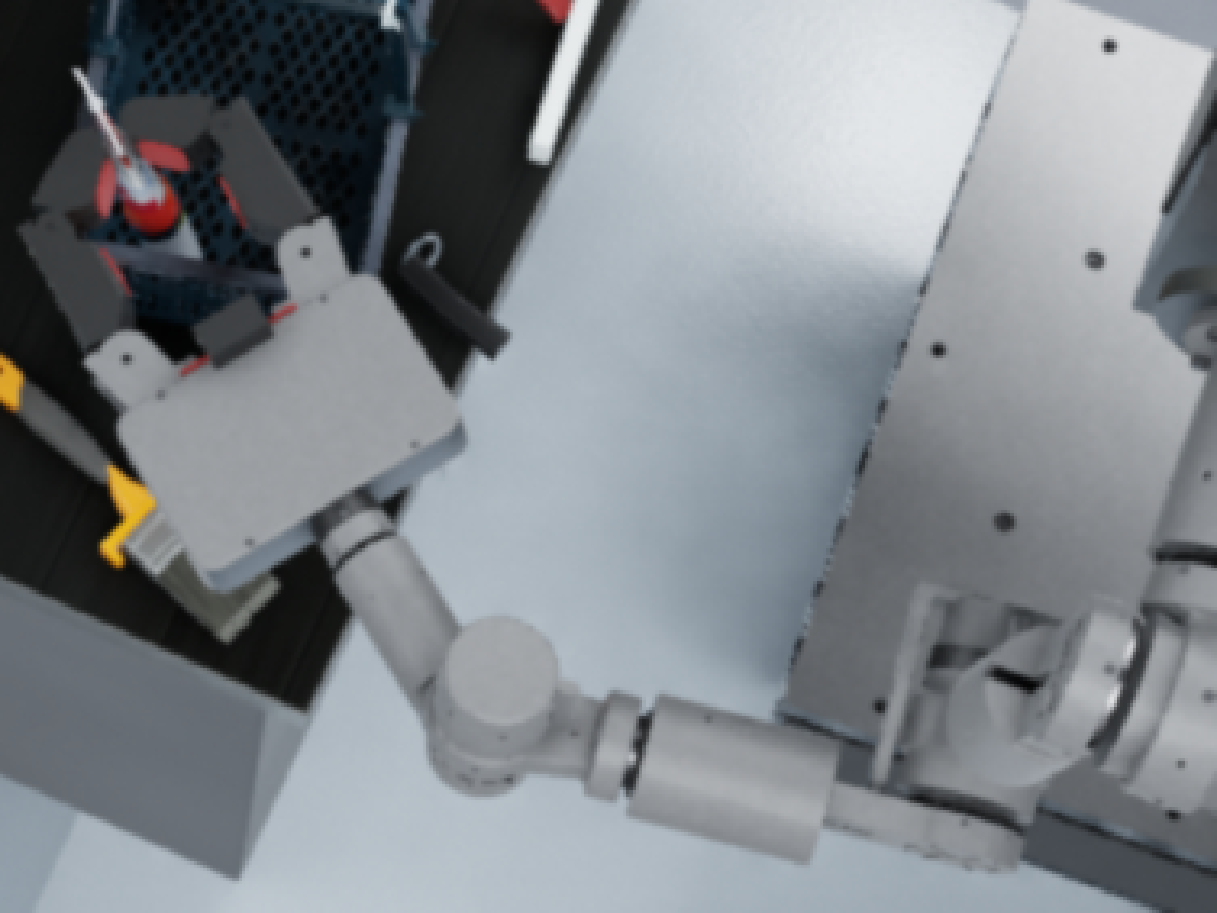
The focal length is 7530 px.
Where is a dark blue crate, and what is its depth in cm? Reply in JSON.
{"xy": [117, 50], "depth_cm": 449.3}
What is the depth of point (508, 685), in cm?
417.3
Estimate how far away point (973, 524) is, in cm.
485.2
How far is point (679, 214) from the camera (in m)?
5.349
